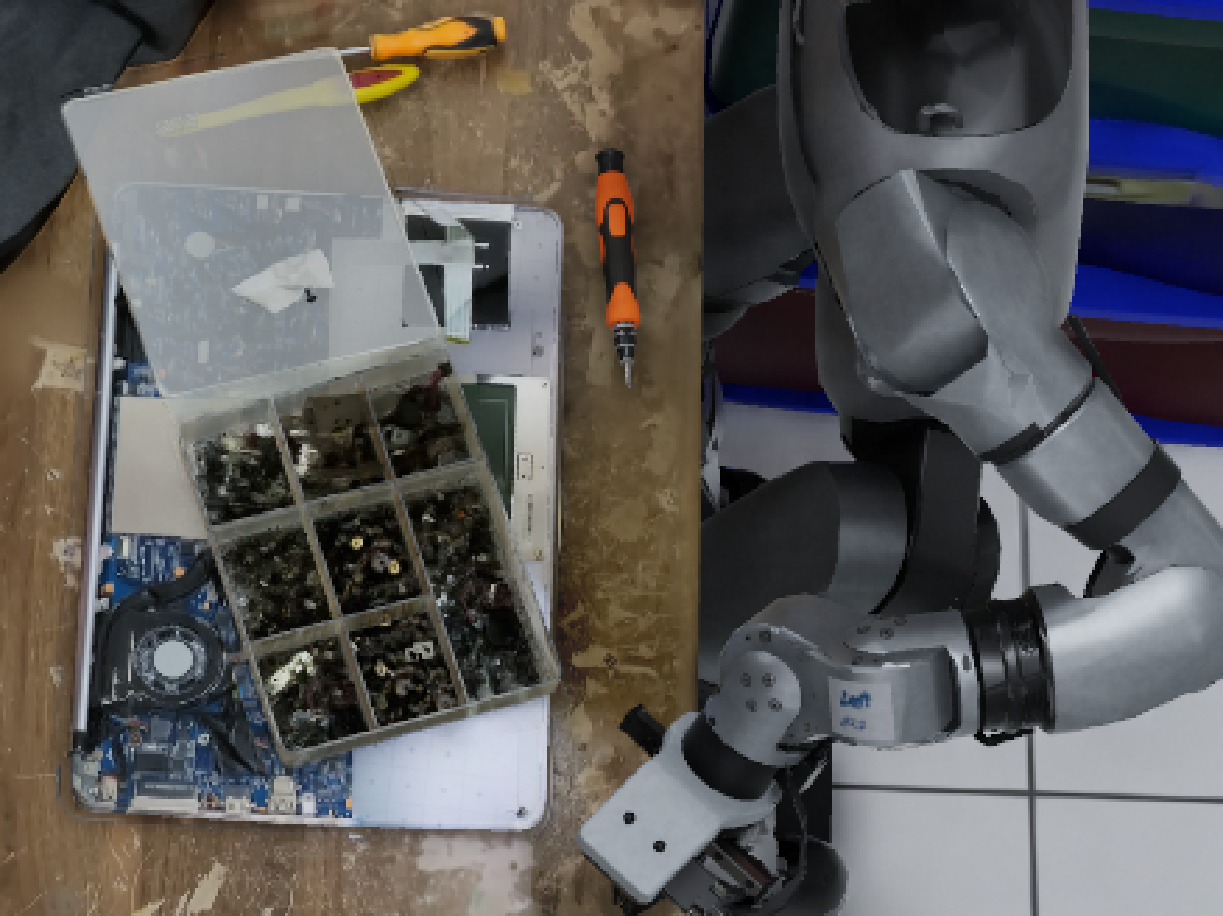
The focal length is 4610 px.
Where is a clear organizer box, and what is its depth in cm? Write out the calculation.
Position in the image: (302, 238)
Edge pixels: (179, 440), (446, 352)
Span in pixels = sqrt((446 - 179)^2 + (440 - 352)^2) = 281 px
True span ≈ 14.3 cm
Depth = focal length * true span / span in pixels = 4610 * 14.3 / 281 = 234.6 cm
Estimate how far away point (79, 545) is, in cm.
232.4
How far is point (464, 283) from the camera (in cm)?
239.8
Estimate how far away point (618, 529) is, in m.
2.369
